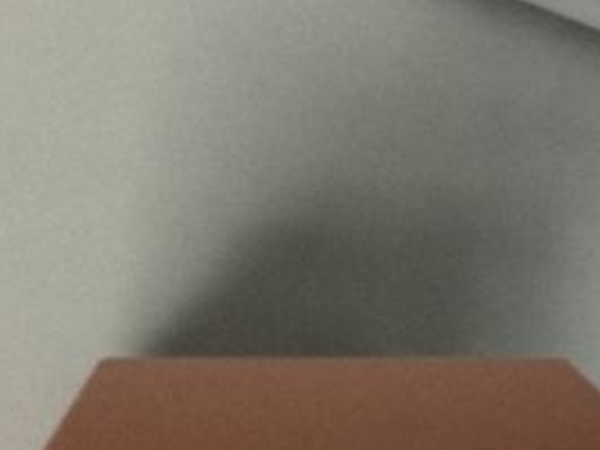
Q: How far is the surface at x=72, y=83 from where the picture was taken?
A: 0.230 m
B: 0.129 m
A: A
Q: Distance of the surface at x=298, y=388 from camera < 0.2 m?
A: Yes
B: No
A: A
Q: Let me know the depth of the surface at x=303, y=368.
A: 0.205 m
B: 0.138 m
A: B
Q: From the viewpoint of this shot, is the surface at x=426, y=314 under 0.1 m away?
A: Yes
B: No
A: B
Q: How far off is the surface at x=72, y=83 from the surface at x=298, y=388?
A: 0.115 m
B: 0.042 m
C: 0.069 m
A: A
